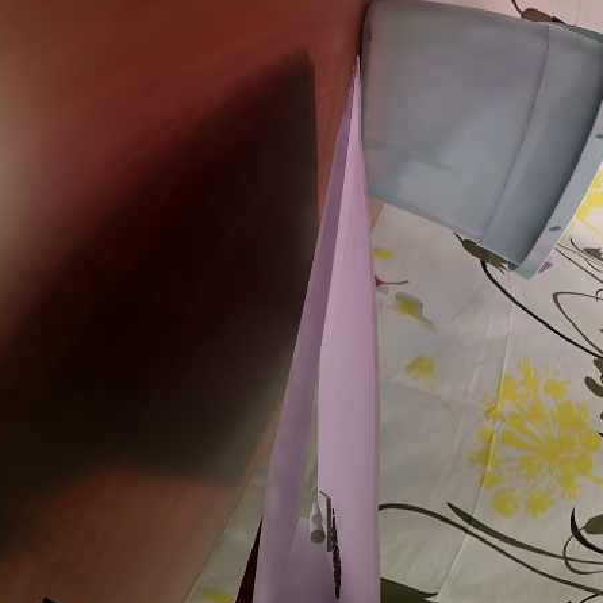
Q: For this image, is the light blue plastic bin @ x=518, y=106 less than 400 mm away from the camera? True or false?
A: True.
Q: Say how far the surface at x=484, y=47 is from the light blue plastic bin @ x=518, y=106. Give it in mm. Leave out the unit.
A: 55
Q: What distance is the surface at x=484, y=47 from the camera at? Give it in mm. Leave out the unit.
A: 173
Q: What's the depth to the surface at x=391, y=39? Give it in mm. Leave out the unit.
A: 206
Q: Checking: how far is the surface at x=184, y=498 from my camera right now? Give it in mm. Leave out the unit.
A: 211
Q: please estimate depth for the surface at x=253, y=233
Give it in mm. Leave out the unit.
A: 189
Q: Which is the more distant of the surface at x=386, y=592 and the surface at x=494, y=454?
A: surface at x=494, y=454
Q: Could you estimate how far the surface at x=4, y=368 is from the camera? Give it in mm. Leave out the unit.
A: 68
